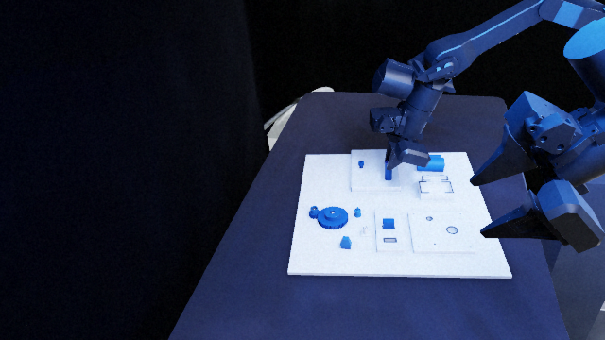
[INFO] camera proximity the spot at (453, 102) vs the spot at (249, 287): The spot at (249, 287).
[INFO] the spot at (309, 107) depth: 133.1 cm.
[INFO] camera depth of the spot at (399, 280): 77.1 cm.
